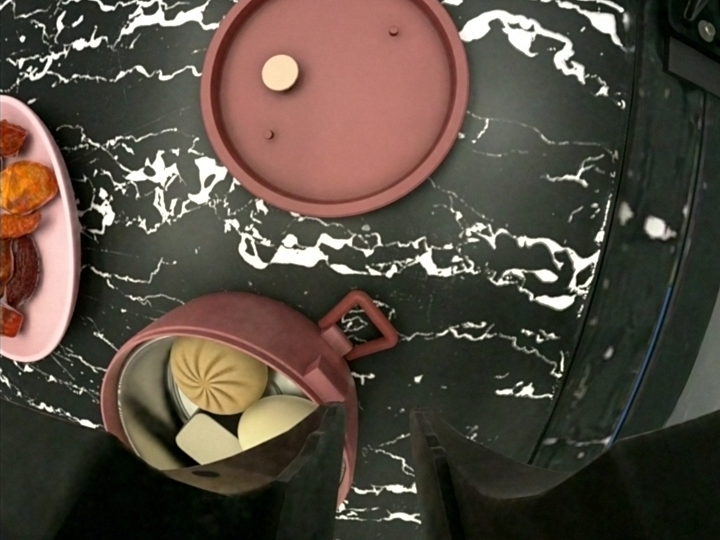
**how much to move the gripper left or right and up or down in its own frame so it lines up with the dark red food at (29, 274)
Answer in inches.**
It's 9.9 inches to the left and 0.9 inches down.

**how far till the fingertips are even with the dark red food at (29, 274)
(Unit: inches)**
It's 3.4 inches.

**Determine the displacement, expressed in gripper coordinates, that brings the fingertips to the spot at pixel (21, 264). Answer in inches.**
The fingertips will meet the spot at pixel (21, 264) after a gripper-frame move of 10.1 inches to the left, 0.6 inches down and 3.4 inches forward.

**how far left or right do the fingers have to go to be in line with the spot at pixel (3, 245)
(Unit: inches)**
I'd say 11.0 inches to the left.

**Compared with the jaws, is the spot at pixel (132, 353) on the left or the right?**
The answer is left.

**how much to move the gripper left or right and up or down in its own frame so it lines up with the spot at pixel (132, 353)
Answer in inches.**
The in-plane displacement from the gripper axis to the spot at pixel (132, 353) amounts to 5.1 inches to the left and 1.5 inches down.

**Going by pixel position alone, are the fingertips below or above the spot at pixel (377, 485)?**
In the image, the fingertips are above the spot at pixel (377, 485).

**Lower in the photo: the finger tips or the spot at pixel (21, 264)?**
The finger tips are lower in the photo.

